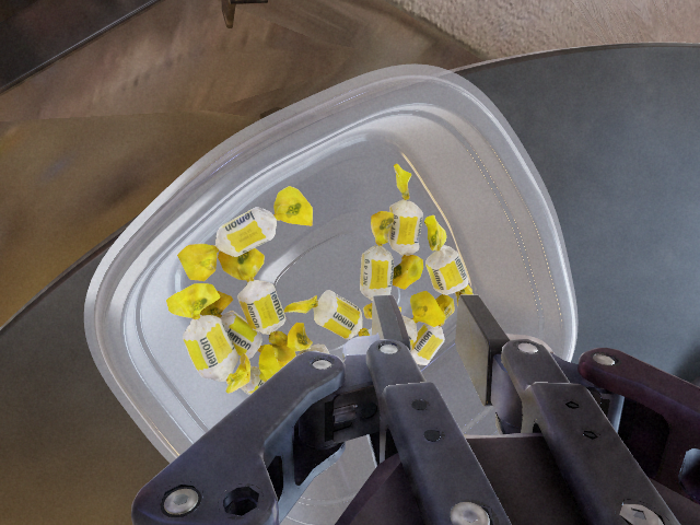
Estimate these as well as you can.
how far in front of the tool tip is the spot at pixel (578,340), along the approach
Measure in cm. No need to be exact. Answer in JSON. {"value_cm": 9}
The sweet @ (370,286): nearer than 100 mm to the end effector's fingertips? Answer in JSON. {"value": true}
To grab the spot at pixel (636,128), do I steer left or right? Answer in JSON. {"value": "right"}
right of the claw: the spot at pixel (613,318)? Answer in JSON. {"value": true}
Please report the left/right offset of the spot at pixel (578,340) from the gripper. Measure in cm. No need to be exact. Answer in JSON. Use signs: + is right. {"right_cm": 11}
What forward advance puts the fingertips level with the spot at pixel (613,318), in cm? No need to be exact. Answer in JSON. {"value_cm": 10}
